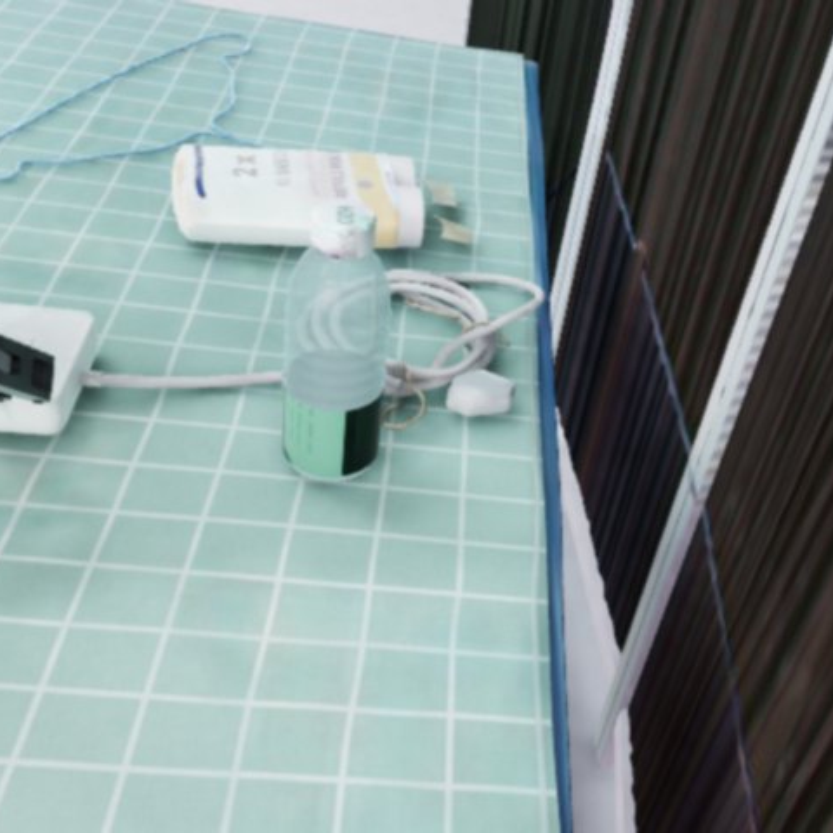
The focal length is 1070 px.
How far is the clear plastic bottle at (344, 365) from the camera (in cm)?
58.9
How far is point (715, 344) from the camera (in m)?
0.98
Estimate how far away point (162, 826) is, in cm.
45.8
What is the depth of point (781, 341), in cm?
81.8
